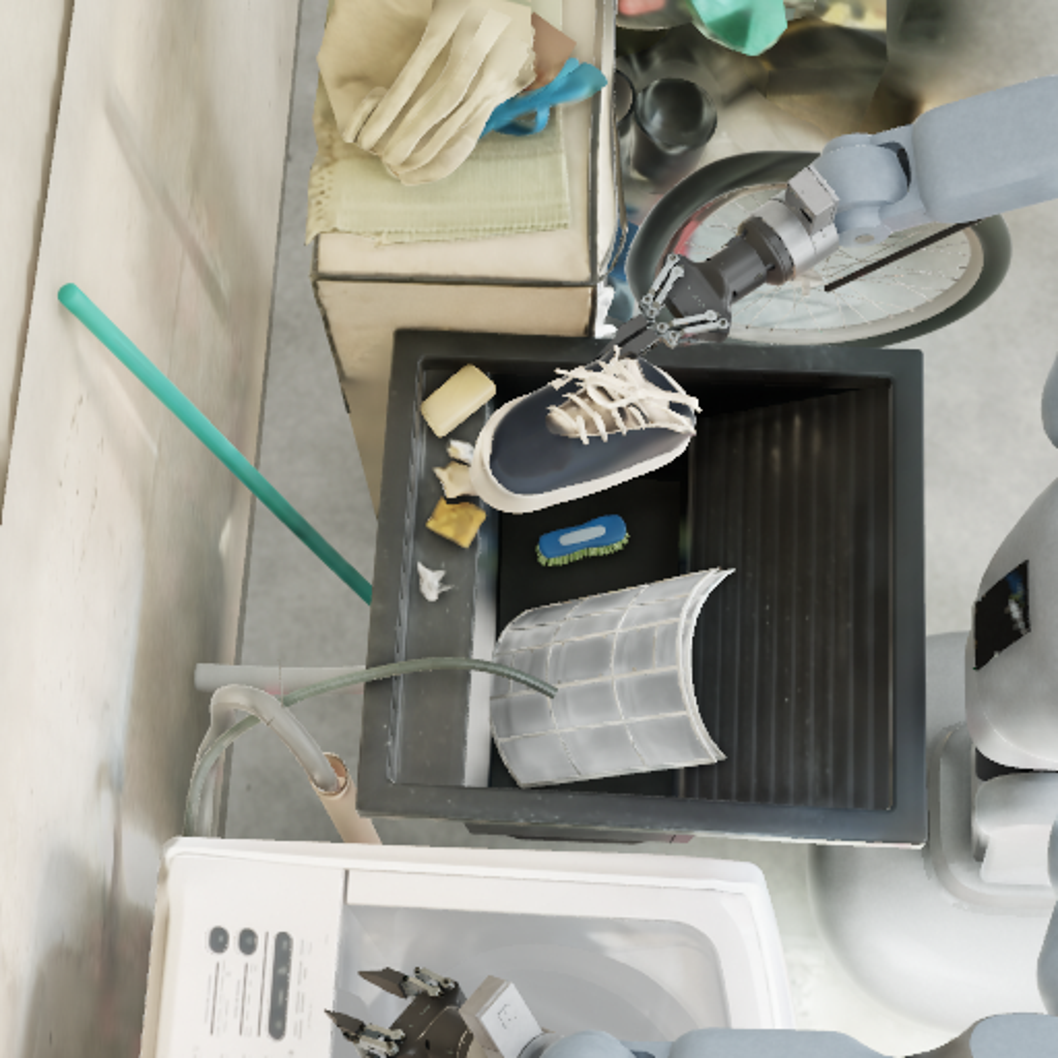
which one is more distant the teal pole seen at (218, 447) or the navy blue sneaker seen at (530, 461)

the teal pole

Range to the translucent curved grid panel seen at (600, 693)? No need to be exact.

about 241 cm

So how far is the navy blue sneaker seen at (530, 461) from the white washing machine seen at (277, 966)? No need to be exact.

about 57 cm

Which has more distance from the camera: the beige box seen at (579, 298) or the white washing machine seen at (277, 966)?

the beige box

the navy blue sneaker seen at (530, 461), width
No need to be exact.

about 11 cm

